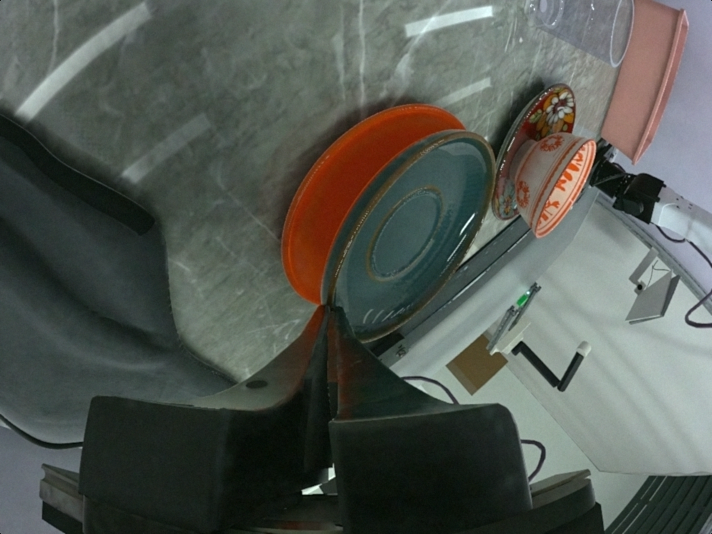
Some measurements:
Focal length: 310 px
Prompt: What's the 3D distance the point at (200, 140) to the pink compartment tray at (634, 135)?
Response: 0.60 m

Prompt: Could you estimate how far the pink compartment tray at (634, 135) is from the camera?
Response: 0.33 m

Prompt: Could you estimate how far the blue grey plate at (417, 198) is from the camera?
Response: 0.16 m

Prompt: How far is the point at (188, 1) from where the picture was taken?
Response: 0.07 m

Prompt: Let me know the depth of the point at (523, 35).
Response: 0.16 m

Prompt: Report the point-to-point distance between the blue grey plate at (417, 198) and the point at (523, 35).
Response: 0.17 m

